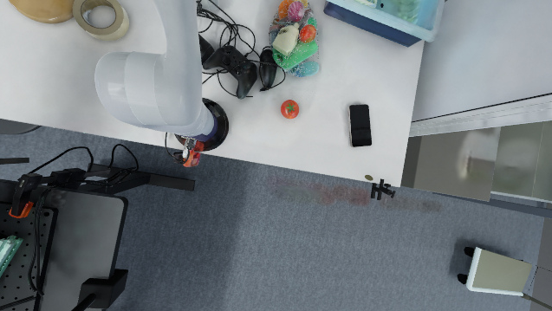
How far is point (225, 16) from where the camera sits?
561 mm

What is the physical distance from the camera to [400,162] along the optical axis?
27.23 inches

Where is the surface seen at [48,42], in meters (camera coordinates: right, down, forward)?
(-0.600, -0.300, 0.476)

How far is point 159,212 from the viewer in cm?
120.0

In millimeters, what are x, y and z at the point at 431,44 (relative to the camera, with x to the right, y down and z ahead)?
(610, -435, 710)

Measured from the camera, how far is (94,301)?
1.435 feet

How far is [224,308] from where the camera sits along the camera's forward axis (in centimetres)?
129.0

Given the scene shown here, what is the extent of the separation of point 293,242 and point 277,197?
0.368 metres

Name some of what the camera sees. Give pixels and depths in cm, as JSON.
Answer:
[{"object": "red tomato toy", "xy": [290, 108], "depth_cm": 55.1}, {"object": "masking tape", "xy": [81, 9], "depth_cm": 46.8}, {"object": "black game controller", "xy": [231, 59], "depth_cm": 51.9}, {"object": "smartphone", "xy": [363, 121], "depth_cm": 64.6}]

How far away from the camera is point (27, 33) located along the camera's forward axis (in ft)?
1.533

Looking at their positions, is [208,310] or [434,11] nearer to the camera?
[434,11]

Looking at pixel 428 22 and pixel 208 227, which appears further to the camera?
pixel 208 227

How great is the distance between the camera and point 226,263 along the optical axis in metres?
1.288

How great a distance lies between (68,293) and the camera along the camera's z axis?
0.447m

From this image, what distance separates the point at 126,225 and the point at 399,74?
1.698 meters

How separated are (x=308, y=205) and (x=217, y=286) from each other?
87.0 centimetres

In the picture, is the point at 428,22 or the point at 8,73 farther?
the point at 428,22

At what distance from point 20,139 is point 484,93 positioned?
218.1cm
